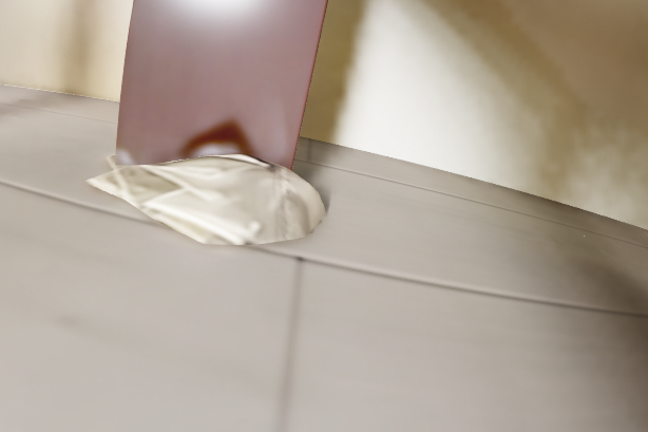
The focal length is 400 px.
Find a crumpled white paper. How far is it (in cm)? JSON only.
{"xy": [176, 200], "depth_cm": 18.9}
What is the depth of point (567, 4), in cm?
31.7
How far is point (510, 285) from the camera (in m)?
0.185
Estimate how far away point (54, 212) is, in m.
0.168
